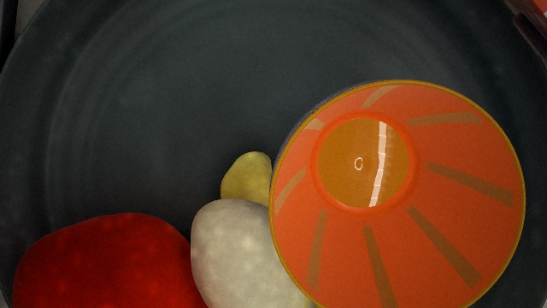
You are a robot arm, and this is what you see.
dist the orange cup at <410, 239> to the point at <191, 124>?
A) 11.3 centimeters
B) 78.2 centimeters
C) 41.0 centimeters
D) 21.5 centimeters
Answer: A
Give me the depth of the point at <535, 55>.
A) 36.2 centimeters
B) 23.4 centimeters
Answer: B
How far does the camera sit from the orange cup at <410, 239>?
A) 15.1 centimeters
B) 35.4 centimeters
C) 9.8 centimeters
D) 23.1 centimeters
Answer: D
